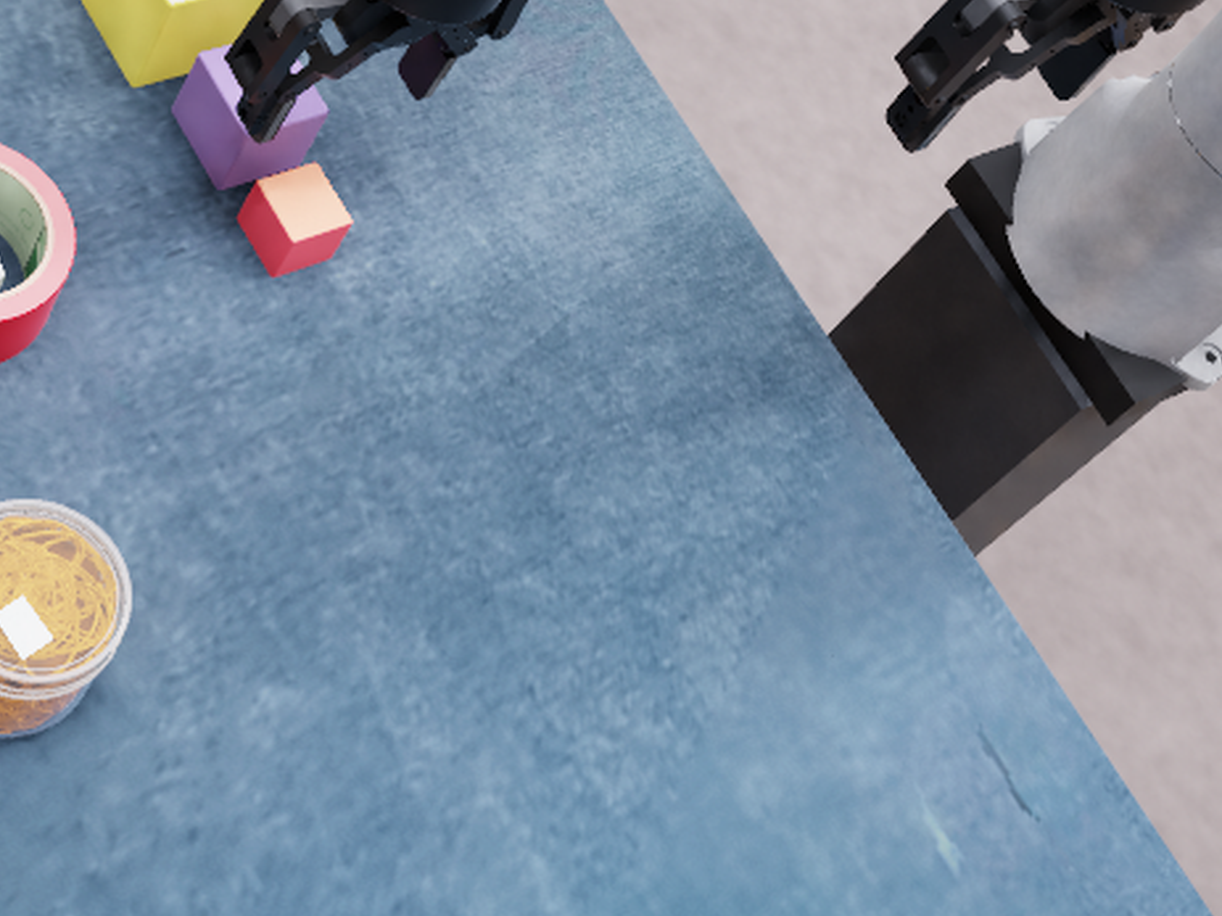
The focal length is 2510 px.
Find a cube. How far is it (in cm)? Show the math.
Location: (283, 241)
Endpoints: (268, 177), (319, 261)
Size in pixels = sqrt((319 - 268)^2 + (261 - 177)^2) = 98 px
Actual size: about 5.1 cm
Depth = focal length * actual size / size in pixels = 2510 * 5.1 / 98 = 130.6 cm
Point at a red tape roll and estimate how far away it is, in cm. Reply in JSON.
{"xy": [1, 188], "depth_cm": 117.0}
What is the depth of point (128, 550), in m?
1.132
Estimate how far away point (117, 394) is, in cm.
117.3
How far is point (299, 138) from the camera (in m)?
1.255
